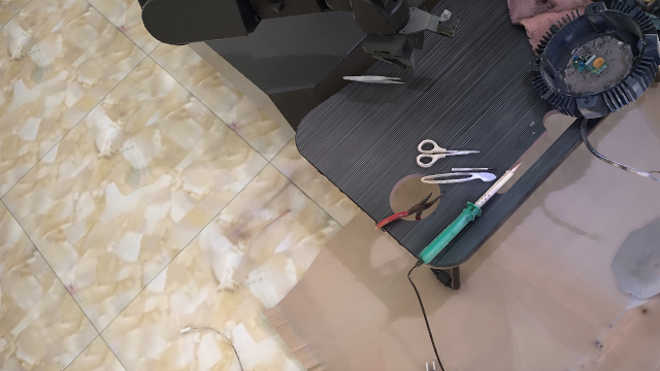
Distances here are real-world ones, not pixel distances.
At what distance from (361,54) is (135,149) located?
663 millimetres

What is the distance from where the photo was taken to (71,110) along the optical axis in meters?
1.952

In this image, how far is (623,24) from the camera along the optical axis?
1.159 meters

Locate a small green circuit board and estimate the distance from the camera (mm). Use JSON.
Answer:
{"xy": [593, 66], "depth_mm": 1164}

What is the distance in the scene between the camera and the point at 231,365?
4.845 feet

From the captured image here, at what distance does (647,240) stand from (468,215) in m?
0.368

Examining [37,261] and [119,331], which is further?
[37,261]

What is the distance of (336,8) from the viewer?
1142mm

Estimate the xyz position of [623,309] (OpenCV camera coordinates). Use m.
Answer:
(0.473, 0.200, 1.272)

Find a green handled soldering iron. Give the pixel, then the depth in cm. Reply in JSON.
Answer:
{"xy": [431, 250], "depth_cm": 111.9}

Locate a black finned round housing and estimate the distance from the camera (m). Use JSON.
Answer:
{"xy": [592, 30], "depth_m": 1.198}

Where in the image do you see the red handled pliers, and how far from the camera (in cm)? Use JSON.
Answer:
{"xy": [422, 204], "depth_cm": 119.0}

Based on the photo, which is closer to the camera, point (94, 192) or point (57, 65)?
point (94, 192)

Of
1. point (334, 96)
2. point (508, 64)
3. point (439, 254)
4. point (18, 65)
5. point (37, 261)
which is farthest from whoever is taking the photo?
point (18, 65)

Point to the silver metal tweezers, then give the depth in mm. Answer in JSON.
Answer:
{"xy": [385, 80], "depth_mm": 1329}

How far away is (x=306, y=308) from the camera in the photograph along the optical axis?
57.55 inches

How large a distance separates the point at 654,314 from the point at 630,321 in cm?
3.7

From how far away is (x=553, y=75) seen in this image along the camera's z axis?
119.6 centimetres

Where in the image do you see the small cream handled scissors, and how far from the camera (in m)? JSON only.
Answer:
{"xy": [434, 157], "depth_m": 1.224}

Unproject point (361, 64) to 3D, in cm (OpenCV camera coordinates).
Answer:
(5.7, -21.9, 142.9)

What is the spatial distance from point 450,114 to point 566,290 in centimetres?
35.8

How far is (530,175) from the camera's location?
45.62 inches

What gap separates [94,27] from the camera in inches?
81.43
